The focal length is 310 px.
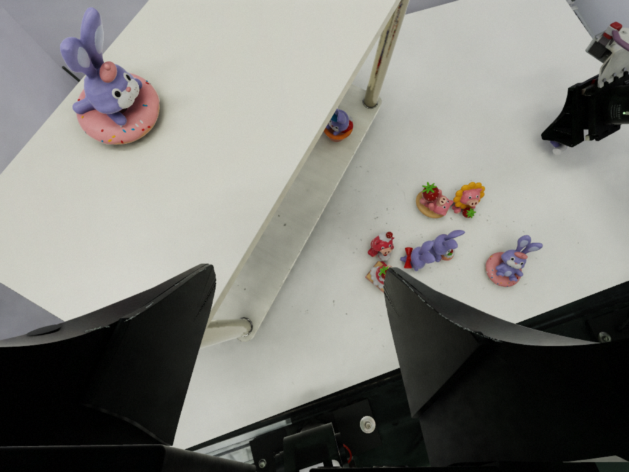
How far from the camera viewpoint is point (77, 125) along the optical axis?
0.844ft

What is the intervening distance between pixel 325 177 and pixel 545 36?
2.103 feet

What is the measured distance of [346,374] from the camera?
53.5 cm

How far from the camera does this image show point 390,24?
0.423 m

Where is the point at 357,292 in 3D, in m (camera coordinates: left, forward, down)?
(-0.077, 0.570, 0.102)

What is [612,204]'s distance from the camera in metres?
0.619

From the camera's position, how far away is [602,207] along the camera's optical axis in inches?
24.29

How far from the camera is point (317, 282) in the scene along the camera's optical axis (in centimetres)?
57.3

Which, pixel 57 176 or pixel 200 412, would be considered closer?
pixel 57 176

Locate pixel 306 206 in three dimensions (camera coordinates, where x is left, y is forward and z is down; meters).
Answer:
(0.014, 0.542, -0.051)

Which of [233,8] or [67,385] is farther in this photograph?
[233,8]

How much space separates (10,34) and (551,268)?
101.0 centimetres

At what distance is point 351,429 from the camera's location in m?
0.506

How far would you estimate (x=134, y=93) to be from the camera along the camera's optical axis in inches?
8.98

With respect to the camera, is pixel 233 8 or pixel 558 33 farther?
pixel 558 33

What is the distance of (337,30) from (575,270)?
0.608 meters

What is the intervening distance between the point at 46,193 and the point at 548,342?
315 mm
